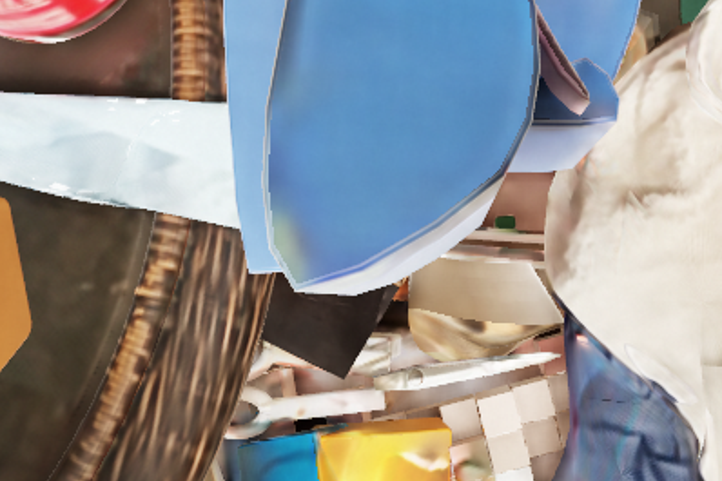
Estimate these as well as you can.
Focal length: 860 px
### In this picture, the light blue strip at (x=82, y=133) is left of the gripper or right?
left

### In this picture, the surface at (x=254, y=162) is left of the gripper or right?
left

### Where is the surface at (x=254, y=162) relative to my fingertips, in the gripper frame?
3.6 cm to the left, 2.4 cm down, 7.6 cm forward

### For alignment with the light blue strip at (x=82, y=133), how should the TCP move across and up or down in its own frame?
18.6 cm to the left, 12.1 cm down

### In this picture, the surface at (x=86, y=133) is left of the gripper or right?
left

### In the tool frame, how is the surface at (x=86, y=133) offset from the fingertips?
18.5 cm to the left, 12.1 cm down, 32.6 cm forward

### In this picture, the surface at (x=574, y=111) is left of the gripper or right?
right

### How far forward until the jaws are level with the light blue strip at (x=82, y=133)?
32.6 cm

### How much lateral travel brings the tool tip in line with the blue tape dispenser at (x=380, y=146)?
0.9 cm to the left

